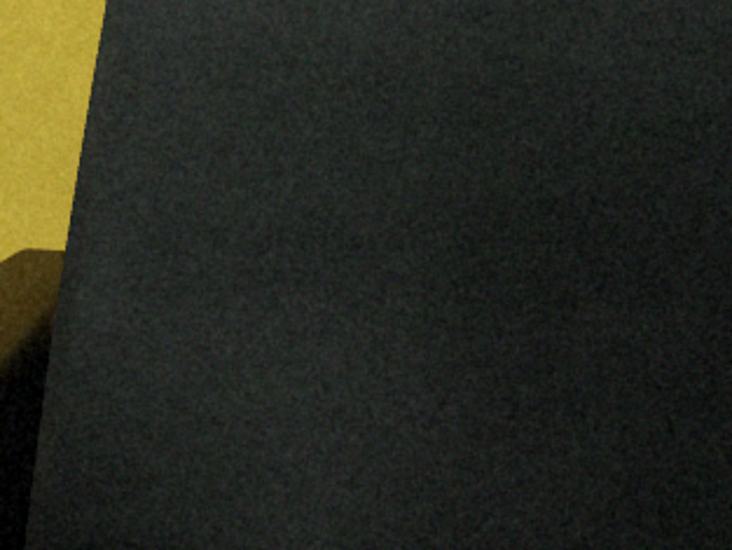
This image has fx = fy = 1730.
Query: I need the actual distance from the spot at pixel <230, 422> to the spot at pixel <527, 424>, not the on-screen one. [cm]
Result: about 1.4 centimetres
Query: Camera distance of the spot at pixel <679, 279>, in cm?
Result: about 8.2 centimetres
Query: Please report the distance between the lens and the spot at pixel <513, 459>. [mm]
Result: about 83 millimetres
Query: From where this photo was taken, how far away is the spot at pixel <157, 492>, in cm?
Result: about 8.3 centimetres
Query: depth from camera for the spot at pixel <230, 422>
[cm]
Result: about 8.2 centimetres
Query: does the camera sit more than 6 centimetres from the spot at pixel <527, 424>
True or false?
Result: true
